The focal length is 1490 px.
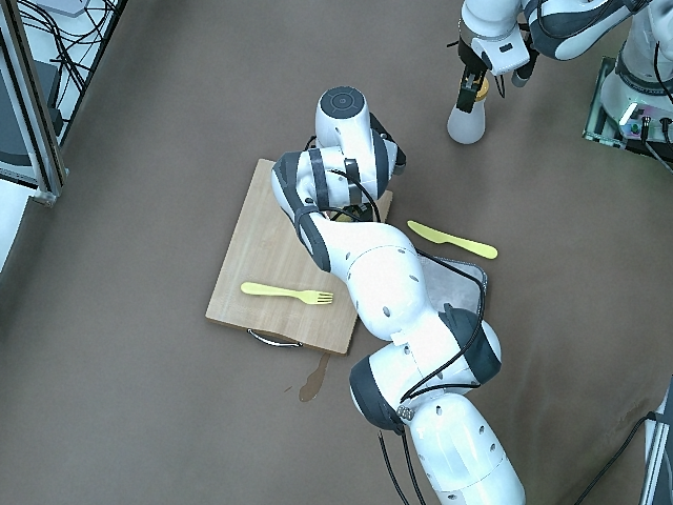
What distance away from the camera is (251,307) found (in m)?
2.63

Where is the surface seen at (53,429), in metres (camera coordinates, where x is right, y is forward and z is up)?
(-0.482, 2.543, -0.302)

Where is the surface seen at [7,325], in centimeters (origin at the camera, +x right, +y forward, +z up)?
(-57.7, 262.4, -12.8)

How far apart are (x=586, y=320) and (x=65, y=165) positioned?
39.01 inches

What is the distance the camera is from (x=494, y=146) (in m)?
2.80

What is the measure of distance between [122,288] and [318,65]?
1.925ft

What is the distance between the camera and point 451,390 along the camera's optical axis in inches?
80.83

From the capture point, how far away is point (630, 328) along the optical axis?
2648 mm

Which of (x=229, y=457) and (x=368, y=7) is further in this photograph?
(x=368, y=7)

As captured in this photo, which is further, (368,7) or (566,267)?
(368,7)

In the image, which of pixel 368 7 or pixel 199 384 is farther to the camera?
pixel 368 7

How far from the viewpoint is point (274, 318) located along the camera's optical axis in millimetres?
2622

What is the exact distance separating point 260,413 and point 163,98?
660 millimetres

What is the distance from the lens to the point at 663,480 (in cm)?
330.3

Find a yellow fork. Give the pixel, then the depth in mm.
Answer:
[248,286], 2640 mm

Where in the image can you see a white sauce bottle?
(461, 123)

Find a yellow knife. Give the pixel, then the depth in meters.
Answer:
[420, 227], 2.721 meters

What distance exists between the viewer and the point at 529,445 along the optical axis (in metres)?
2.55

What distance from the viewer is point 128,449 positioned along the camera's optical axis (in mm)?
2530

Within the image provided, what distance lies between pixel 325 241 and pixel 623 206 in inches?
31.52
